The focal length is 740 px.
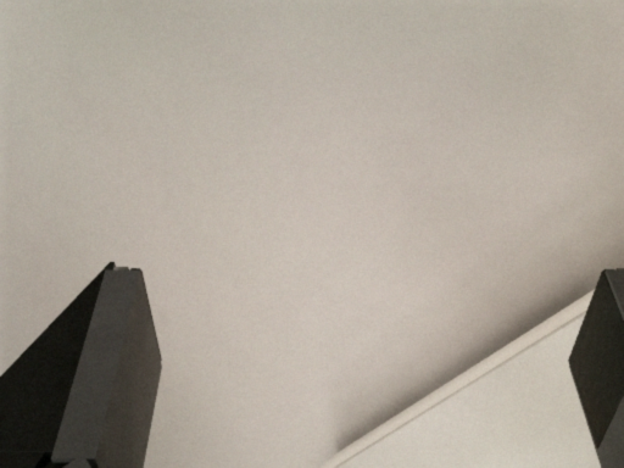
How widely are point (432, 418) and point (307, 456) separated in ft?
0.339

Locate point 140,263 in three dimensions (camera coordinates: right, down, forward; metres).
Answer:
(-0.092, 0.016, 0.400)

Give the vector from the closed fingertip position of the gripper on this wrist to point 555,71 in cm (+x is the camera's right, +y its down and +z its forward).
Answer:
(8.5, -7.2, 14.7)

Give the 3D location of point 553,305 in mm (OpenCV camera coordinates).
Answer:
(99, 29, 304)

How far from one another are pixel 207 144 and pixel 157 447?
0.567ft

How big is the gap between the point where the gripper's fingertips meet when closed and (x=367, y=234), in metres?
0.194

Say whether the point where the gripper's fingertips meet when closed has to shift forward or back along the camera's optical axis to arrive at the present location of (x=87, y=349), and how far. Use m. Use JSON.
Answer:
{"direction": "back", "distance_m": 0.030}

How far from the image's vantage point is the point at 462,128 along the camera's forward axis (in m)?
0.311

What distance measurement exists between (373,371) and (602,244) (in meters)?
0.118

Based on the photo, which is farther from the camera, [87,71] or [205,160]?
[87,71]

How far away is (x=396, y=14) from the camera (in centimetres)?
31.7

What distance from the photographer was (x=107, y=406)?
0.107m

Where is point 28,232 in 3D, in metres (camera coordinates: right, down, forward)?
(-0.166, -0.001, 0.435)

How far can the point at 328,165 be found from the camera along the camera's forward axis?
0.341 metres

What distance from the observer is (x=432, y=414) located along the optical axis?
11.26 inches

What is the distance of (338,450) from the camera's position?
0.360 metres

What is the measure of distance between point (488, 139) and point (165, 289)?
18.8 centimetres

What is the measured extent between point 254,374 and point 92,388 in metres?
0.272

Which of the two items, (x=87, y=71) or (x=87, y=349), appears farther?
(x=87, y=71)

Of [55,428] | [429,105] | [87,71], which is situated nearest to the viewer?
[55,428]

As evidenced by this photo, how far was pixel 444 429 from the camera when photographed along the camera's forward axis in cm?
28.5

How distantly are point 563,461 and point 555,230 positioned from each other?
0.296 feet

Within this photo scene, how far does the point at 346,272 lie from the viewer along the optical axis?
345mm

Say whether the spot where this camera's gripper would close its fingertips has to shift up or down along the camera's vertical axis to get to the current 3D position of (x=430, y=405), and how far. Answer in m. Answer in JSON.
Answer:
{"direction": "down", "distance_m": 0.059}

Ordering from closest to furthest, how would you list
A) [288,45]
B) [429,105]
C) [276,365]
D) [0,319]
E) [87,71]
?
[429,105]
[288,45]
[276,365]
[87,71]
[0,319]

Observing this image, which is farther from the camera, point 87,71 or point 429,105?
point 87,71

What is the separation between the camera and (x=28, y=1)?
1.346 ft
